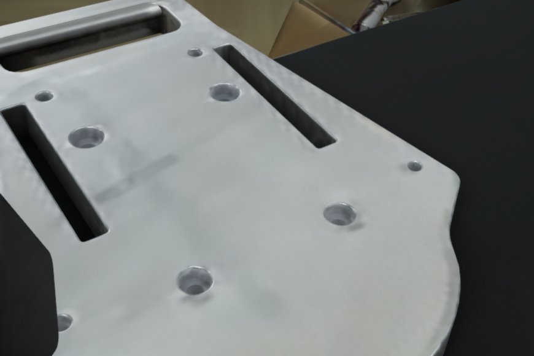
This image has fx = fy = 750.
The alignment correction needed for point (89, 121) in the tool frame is 11 cm left and 3 cm down.
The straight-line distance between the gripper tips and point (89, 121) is 28 cm.
